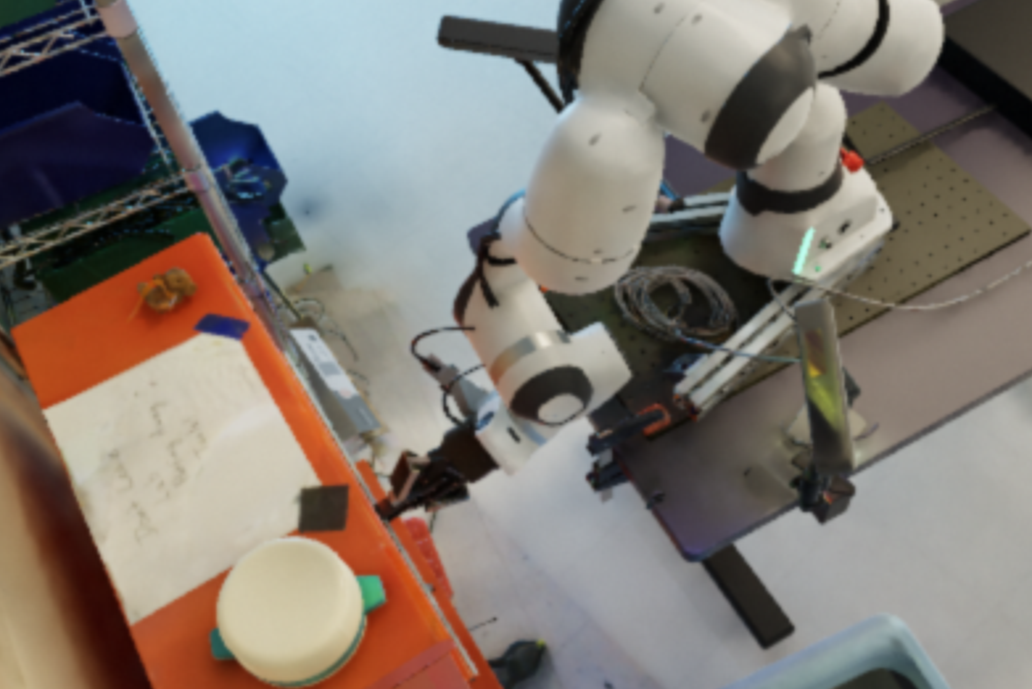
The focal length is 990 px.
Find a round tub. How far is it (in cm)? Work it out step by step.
Location: (273, 619)
Opposite edges: (261, 679), (327, 546)
Size in the image = √((327 - 261)² + (679 - 546)²) = 148 px
Real size ≈ 12.5 cm
Distance from the camera = focal length · real size / size in the image = 990 · 12.5 / 148 = 83.6 cm
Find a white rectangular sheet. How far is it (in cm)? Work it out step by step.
Location: (162, 471)
Opposite edges: (81, 508), (285, 418)
Size in the image = √((285 - 81)² + (508 - 418)²) = 223 px
Real size ≈ 21.9 cm
Distance from the camera = focal length · real size / size in the image = 990 · 21.9 / 223 = 97.2 cm
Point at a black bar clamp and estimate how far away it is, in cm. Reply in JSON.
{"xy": [605, 436], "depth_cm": 120.2}
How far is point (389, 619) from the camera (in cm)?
90.5
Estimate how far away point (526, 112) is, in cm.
265.1
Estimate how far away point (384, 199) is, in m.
2.543
